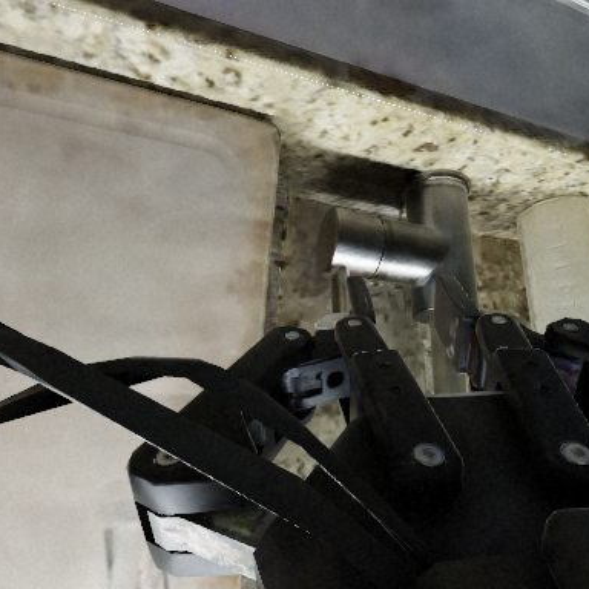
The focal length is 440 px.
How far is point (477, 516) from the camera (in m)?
0.071
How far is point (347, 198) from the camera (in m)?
0.364
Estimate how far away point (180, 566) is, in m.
0.085
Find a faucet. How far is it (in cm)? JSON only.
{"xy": [348, 244], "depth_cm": 28.2}
